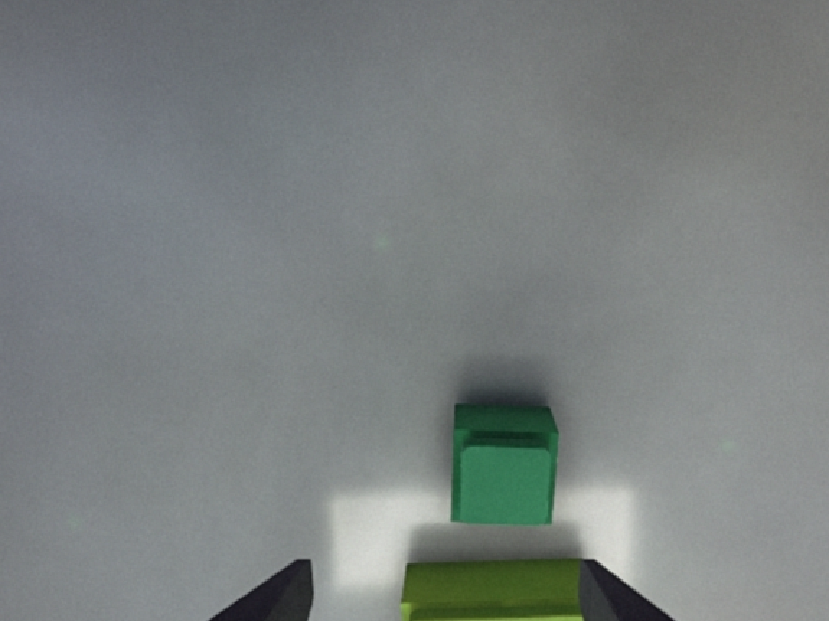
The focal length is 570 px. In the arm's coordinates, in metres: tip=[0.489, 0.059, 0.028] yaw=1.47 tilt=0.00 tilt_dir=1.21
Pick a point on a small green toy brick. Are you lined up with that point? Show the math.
Small green toy brick: at (506, 447)
Where the gripper would land: (451, 411)
Offset right in the image ~ 0.016 m
Offset up in the image ~ 0.001 m
Image right, in the arm's axes = (cos(yaw), sin(yaw)) = (cos(1.47), sin(1.47)) = (0.101, 0.995)
Image up, in the arm's axes = (-sin(yaw), cos(yaw)) = (-0.995, 0.101)
Move = offset right * image right + offset up * image up = 0.016 * (0.101, 0.995) + 0.001 * (-0.995, 0.101) = (0.001, 0.016) m
Goal = tip + move = (0.489, 0.059) + (0.001, 0.016) = (0.490, 0.075) m
Distance to move = sqrt(0.001**2 + 0.016**2) = 0.016 m
Lined up (within 0.02 m)? 0.016 < 0.02, so yes
